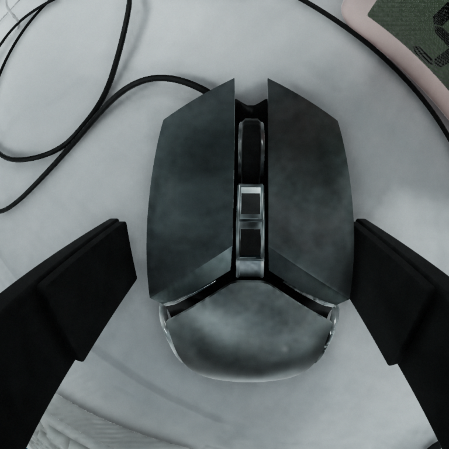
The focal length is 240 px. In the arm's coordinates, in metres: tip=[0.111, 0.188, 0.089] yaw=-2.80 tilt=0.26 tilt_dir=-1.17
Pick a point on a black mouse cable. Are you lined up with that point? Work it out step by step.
Black mouse cable: at (178, 80)
Going straight down, the gripper lands at: (237, 244)
Error right in the picture ~ -0.023 m
Error up in the picture ~ 0.066 m
Picture right, in the arm's axes = (cos(yaw), sin(yaw)) = (cos(-2.80), sin(-2.80)) = (-0.942, -0.335)
Picture up, in the arm's axes = (-sin(yaw), cos(yaw)) = (0.335, -0.942)
Move = error right * picture right + error up * picture up = -0.023 * (-0.942, -0.335) + 0.066 * (0.335, -0.942) = (0.044, -0.054) m
Target = tip + move = (0.111, 0.188) + (0.044, -0.054) = (0.155, 0.134) m
Length of the move = sqrt(0.044**2 + (-0.054)**2) = 0.070 m
Lined up (within 0.02 m)? 0.070 >= 0.02, so no
